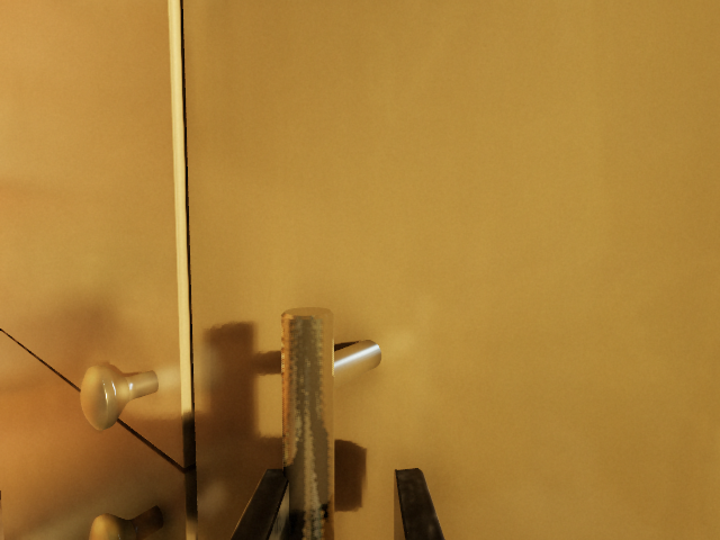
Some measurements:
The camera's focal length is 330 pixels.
Query: How much left-right adjustment before the fingers are lined up with point (316,0)? Use a full sentence.
Result: Compared with the fingertips, point (316,0) sits off to the side by 0.009 m left.
Query: Is point (381,189) on the left or right of the gripper as seen in the photo? Use a full sentence.
Result: To center on point (381,189), the arm must translate right.
Query: Is point (81,305) right of the gripper or left of it? Use a full sentence.
Result: Point (81,305) is positioned to the gripper's left.
